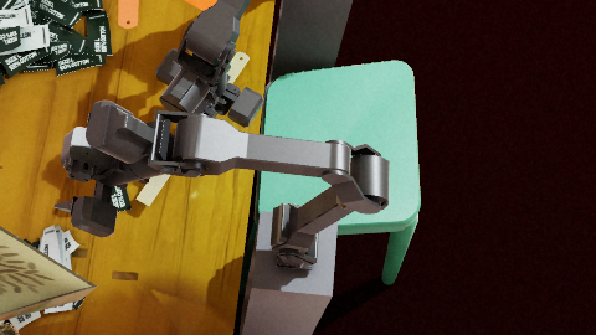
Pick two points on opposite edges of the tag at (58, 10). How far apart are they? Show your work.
Actual size ~ 8.4 cm
Opposite edges: (37, 0), (78, 20)
Size in pixels = sqrt((78 - 37)**2 + (20 - 0)**2) = 46 px
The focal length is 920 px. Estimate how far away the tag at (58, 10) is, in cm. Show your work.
Depth = focal length * actual size / size in pixels = 920 * 8.4 / 46 = 168.0 cm
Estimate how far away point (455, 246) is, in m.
2.444
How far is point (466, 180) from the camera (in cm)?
253.1
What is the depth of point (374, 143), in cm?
204.8
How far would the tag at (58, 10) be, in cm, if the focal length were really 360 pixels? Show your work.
Depth = focal length * actual size / size in pixels = 360 * 8.4 / 46 = 65.7 cm
